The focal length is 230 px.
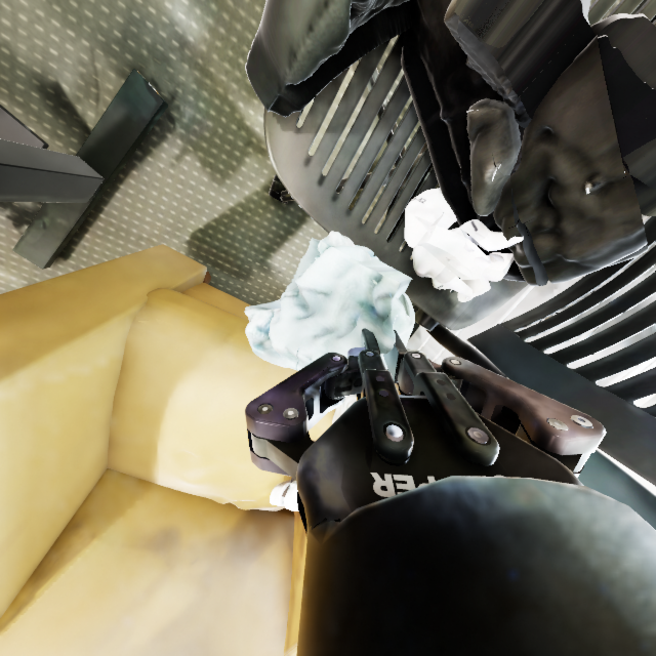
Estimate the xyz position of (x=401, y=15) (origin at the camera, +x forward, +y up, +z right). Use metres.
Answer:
(0.234, 0.311, 0.073)

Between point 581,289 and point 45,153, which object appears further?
point 45,153

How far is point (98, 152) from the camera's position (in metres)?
0.58

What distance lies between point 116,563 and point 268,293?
73.7 centimetres

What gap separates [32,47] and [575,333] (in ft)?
3.77

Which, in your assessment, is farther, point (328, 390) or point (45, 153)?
point (45, 153)

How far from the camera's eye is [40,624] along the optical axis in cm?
41.6

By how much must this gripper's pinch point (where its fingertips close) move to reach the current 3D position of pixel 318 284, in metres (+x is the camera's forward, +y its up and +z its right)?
(0.043, 0.050, -0.045)

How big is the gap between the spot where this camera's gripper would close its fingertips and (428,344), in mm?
627

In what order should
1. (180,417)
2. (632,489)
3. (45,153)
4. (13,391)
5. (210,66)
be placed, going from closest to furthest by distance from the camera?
(632,489) → (13,391) → (180,417) → (45,153) → (210,66)

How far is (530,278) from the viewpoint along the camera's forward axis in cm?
30.0

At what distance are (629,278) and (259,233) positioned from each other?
772 millimetres

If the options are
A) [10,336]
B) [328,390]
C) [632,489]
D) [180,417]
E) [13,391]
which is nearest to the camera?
[328,390]

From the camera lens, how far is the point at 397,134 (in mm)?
308

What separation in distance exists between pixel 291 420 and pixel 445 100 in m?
0.36

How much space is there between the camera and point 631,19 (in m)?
0.18

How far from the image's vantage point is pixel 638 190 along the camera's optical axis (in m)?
0.26

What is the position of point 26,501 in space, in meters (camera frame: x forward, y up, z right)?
(0.333, -0.247, -0.429)

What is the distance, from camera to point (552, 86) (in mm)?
209

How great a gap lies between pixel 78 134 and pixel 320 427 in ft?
3.07

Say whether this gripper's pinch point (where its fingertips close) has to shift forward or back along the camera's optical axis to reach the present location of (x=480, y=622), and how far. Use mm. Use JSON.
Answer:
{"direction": "back", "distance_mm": 146}

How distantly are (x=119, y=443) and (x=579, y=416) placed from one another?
741 mm

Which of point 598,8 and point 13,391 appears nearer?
point 13,391

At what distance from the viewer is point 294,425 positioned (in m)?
0.08

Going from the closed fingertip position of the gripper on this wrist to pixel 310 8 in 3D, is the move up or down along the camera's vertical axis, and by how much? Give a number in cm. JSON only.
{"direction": "up", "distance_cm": 23.3}

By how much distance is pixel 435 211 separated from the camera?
1.033 ft

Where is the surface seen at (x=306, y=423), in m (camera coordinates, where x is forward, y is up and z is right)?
(0.086, -0.035, -0.008)
